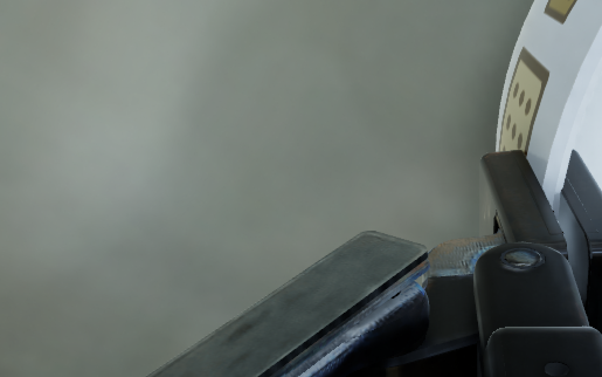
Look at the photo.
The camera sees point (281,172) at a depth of 0.232m.
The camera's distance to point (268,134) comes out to 0.228m.
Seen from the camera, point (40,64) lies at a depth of 0.214m.
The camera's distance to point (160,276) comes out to 0.237m.
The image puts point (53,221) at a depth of 0.228m.
